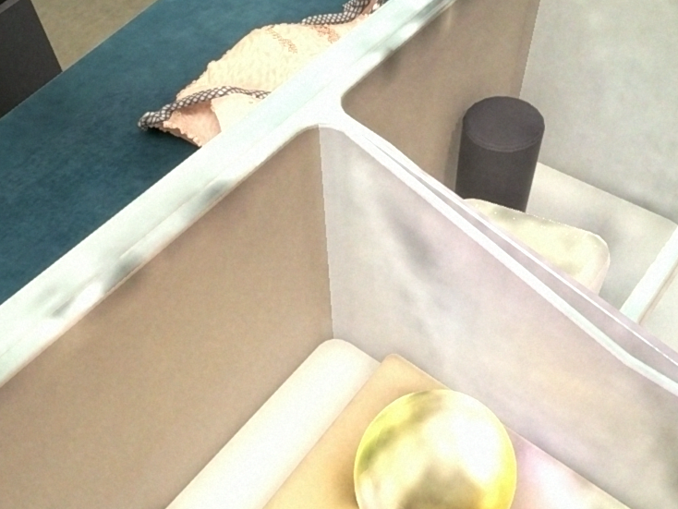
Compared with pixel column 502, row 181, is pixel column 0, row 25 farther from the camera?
Yes

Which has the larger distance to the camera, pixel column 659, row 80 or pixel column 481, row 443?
Pixel column 659, row 80

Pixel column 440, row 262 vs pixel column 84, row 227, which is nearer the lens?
Pixel column 440, row 262

